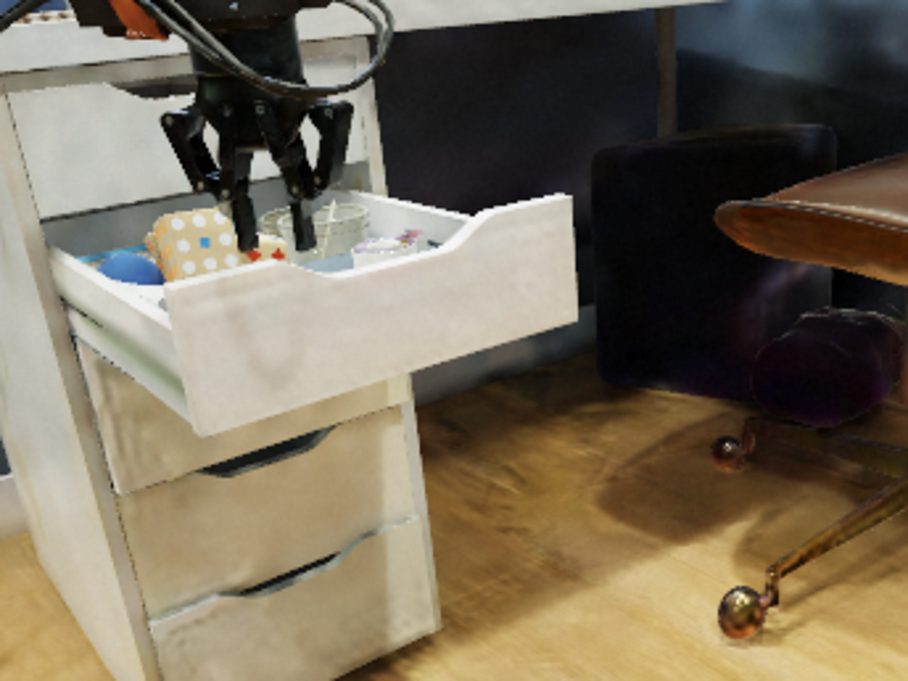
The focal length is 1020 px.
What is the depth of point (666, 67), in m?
2.075
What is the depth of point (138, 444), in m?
0.973
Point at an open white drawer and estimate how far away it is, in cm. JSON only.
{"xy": [476, 302], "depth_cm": 77.1}
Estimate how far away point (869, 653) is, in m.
1.195
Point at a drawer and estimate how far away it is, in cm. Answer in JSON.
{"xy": [325, 611], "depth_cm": 116.2}
